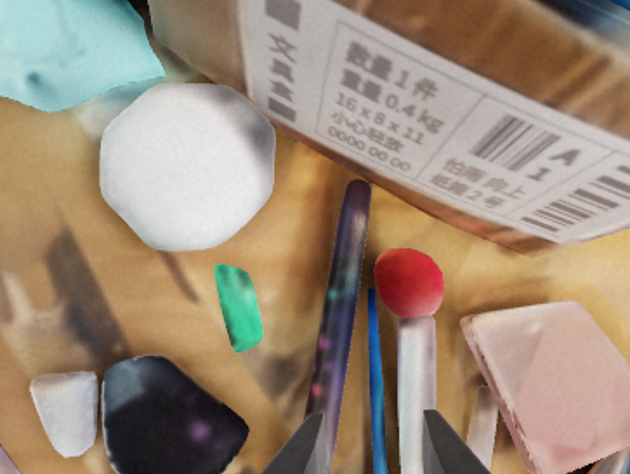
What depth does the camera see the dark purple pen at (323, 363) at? 17 cm
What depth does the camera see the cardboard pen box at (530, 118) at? 12 cm
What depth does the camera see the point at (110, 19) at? 20 cm
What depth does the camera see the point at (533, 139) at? 13 cm
